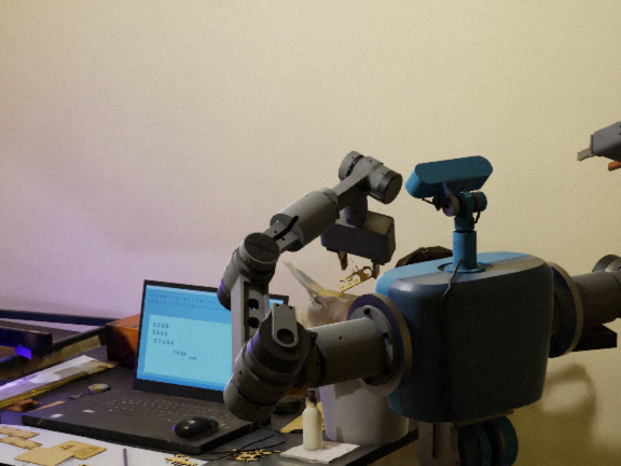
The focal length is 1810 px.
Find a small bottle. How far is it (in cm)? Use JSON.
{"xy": [313, 421], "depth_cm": 342.1}
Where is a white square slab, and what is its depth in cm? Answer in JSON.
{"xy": [332, 454], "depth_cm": 340.8}
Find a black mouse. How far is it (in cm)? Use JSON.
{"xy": [185, 432], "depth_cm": 345.7}
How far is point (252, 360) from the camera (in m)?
2.745
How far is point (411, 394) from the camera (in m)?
2.931
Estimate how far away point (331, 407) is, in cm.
348.0
